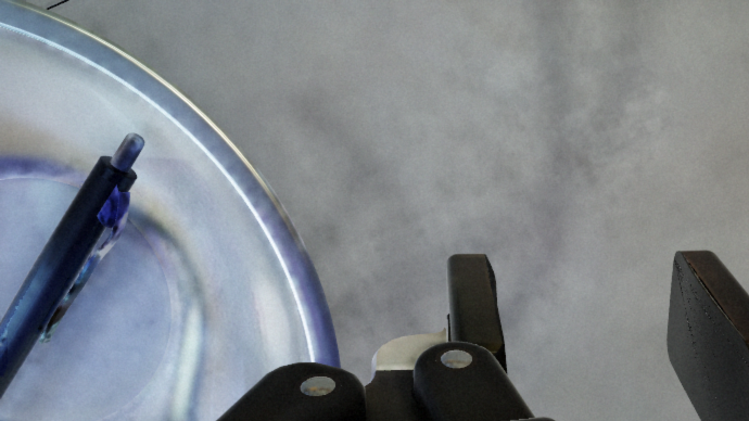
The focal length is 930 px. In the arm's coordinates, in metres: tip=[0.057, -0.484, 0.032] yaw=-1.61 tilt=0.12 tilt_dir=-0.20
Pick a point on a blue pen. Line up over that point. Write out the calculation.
Blue pen: pixel (23, 333)
Spot straight below the gripper: (503, 174)
Error right in the picture ≈ -0.138 m
Error up in the picture ≈ -0.034 m
Picture right, in the arm's axes = (cos(yaw), sin(yaw)) = (cos(-1.61), sin(-1.61)) = (-0.039, -0.999)
Picture up, in the arm's axes = (-sin(yaw), cos(yaw)) = (0.999, -0.039)
Move = error right * picture right + error up * picture up = -0.138 * (-0.039, -0.999) + (-0.034) * (0.999, -0.039) = (-0.029, 0.139) m
New position = tip + move = (0.057, -0.484) + (-0.029, 0.139) = (0.028, -0.345) m
Distance to move = sqrt((-0.029)^2 + 0.139^2) = 0.142 m
Already lined up (within 0.02 m)? 0.142 >= 0.02, so no
